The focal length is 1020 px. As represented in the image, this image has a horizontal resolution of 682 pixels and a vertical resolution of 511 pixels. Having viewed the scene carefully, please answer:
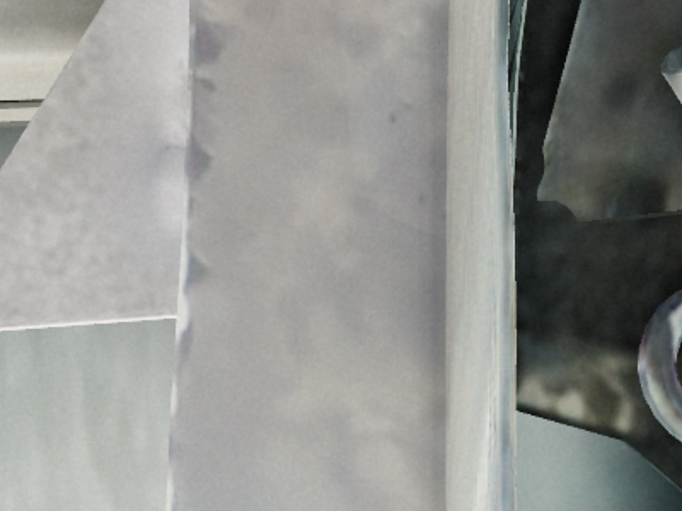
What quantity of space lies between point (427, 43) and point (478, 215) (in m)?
0.090

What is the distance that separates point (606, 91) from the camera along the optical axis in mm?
190

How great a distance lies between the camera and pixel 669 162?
186mm

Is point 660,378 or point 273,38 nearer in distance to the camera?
point 660,378

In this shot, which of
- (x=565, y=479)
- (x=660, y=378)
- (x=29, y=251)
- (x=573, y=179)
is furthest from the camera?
(x=29, y=251)

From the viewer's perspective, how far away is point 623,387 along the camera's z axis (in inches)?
7.66

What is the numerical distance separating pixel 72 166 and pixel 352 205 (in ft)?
1.680

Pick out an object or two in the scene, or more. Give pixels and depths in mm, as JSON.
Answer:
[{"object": "scrap plate", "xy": [667, 128], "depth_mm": 187}]

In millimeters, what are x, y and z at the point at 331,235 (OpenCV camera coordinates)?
(-3, -5, 279)

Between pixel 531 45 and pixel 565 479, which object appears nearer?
pixel 531 45

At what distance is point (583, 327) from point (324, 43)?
12.5 cm

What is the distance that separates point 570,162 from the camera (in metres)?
0.192

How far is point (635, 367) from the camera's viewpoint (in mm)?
195

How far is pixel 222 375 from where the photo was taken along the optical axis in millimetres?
275

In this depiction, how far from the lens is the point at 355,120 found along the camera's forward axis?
0.281m

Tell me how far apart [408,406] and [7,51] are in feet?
2.537

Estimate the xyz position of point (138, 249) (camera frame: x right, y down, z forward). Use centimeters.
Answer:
(-14.8, -0.4, 74.4)

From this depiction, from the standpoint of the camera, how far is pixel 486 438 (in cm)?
18.9
